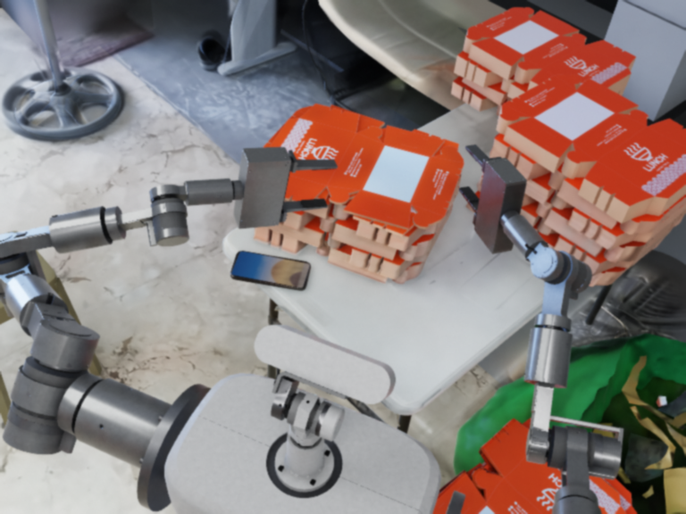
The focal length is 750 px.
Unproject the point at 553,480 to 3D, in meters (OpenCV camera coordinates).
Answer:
(0.452, 0.481, 1.612)

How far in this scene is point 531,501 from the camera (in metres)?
1.576

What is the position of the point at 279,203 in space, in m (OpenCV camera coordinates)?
(-0.124, -0.105, 1.458)

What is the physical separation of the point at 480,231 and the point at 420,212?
0.454 ft

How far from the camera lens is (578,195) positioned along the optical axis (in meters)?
1.616

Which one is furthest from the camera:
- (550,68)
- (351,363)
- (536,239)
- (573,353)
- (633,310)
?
(633,310)

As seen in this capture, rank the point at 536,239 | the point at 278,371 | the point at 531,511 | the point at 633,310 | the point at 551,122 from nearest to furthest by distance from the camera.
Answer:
the point at 278,371
the point at 536,239
the point at 531,511
the point at 551,122
the point at 633,310

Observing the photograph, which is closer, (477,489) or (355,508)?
(355,508)

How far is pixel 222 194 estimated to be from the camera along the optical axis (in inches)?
54.88

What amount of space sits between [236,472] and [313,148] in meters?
0.951

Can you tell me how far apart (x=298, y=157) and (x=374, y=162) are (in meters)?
0.170

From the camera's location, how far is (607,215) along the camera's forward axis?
1.581 meters

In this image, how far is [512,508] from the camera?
1.562m

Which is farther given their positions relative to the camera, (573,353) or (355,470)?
(573,353)

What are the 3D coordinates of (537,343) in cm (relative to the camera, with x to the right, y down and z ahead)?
(33.3, 14.8, 128.4)

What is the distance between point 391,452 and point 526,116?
1030mm

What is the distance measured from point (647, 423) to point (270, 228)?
3.598 feet

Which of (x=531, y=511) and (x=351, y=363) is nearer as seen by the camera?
(x=351, y=363)

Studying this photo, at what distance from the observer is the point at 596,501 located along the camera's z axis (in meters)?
1.133

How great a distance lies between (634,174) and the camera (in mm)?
1585

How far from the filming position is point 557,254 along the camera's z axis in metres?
1.295

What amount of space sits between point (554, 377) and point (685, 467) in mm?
968

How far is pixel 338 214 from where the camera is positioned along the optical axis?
1604 millimetres
